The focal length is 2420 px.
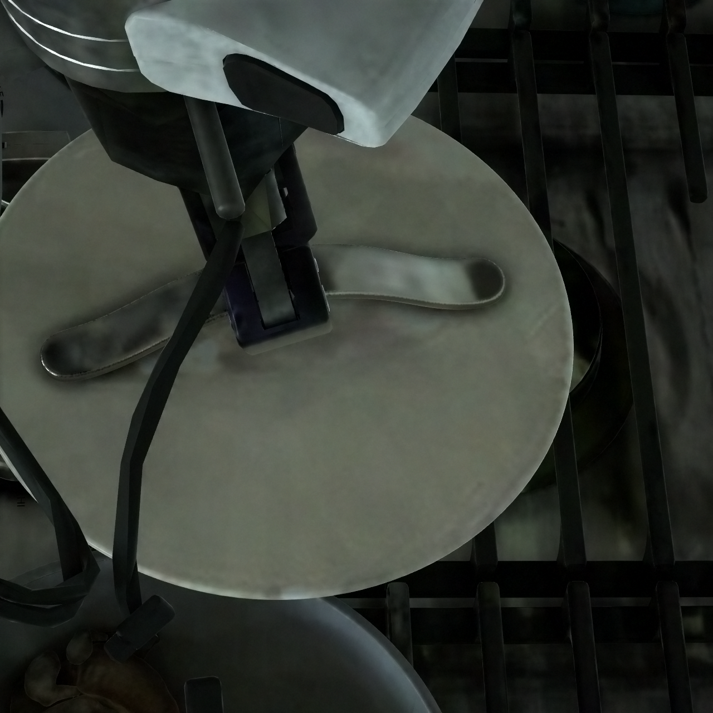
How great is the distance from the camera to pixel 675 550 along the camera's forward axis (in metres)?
1.021

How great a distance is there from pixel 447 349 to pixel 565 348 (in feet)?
0.131

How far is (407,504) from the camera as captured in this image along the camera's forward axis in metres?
0.774

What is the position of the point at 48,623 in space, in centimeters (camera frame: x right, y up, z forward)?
(-7.1, -6.2, 55.8)

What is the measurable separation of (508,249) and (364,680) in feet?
0.509

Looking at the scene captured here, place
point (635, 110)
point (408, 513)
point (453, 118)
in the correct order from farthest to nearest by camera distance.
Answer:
1. point (635, 110)
2. point (453, 118)
3. point (408, 513)

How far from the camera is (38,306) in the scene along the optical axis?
31.61 inches

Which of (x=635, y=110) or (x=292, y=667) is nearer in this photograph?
(x=292, y=667)

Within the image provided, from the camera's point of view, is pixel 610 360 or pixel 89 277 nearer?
pixel 89 277

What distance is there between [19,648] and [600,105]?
384 mm

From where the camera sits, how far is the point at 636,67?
1.107 metres

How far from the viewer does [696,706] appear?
0.985 meters

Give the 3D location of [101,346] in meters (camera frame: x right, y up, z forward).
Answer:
(-0.083, 0.003, 0.788)

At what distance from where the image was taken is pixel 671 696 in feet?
3.018

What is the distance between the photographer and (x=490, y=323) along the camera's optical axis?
81.2cm

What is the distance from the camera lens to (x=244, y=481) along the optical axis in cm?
77.4

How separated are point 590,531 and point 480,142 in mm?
205
